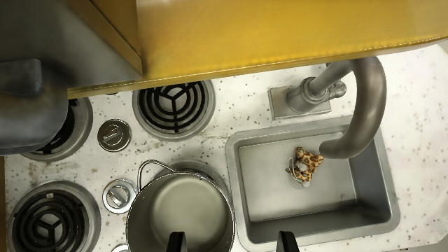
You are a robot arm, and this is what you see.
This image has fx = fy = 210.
the faucet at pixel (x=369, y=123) up/down from approach axis (gripper frame):
3.0 cm up
the faucet horizontal side vs hand:
Right
gripper line-up move for the spot at pixel (x=264, y=37):
1.6 cm to the right and 9.1 cm up
the spot at pixel (x=92, y=154) from gripper fingertips:
31.6 cm
finger-to-stove knob at (x=120, y=197) gap:
26.9 cm
the plush toy lateral position vs fingertips:
12.5 cm to the right
the spot at pixel (x=320, y=129) fingertip range:
30.1 cm
